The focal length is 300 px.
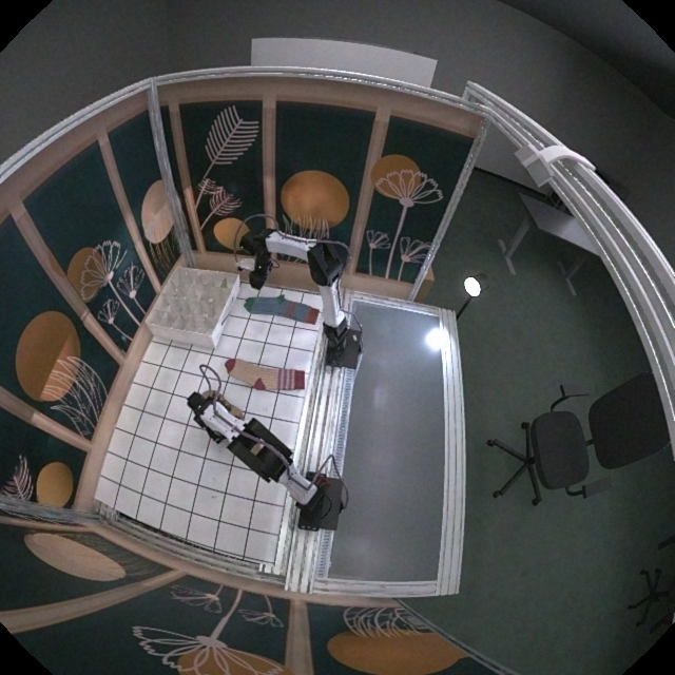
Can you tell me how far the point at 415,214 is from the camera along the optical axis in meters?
1.026

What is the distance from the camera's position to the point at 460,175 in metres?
0.859

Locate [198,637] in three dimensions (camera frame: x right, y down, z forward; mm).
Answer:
(-230, 497, 288)

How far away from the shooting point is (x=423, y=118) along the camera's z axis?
2.370 ft

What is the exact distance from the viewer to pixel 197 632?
305 millimetres

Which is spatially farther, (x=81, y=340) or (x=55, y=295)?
(x=81, y=340)

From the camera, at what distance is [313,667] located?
0.272 metres

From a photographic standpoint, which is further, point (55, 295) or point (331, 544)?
point (331, 544)

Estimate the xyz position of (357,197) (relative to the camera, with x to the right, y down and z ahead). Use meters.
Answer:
(0.069, -0.498, 1.004)

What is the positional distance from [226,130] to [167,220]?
1.566ft

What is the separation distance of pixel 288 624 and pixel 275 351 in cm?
93.9

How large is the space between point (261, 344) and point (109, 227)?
728mm

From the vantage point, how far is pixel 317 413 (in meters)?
1.073

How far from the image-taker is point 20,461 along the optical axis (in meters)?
0.435

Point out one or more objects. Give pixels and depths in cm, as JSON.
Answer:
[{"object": "white compartment box", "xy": [191, 294], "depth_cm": 122.4}, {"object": "striped sock", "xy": [273, 379], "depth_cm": 110.4}, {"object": "blue sock", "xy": [288, 307], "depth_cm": 129.1}]

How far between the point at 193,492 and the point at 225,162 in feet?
3.773

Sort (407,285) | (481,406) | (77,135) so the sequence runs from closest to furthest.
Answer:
(77,135) < (407,285) < (481,406)

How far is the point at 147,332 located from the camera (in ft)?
3.608
